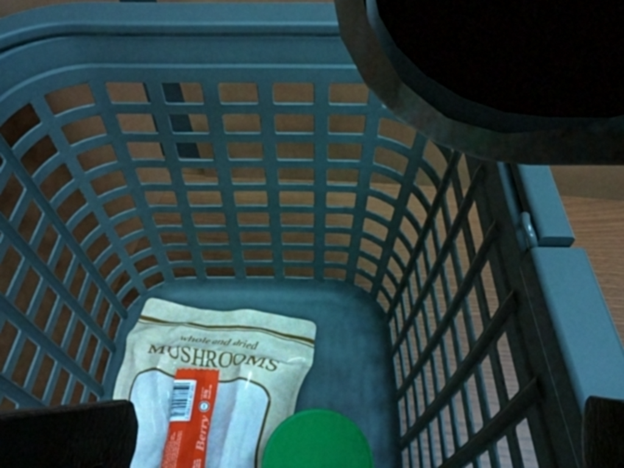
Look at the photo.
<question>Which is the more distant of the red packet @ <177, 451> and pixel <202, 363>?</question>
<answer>pixel <202, 363></answer>
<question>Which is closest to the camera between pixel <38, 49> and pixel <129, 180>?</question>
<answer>pixel <38, 49></answer>
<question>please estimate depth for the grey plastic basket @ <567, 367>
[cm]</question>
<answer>16</answer>
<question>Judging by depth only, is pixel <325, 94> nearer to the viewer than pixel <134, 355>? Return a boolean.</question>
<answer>True</answer>
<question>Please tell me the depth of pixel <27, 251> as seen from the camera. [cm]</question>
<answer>30</answer>
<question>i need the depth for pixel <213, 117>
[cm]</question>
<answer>32</answer>
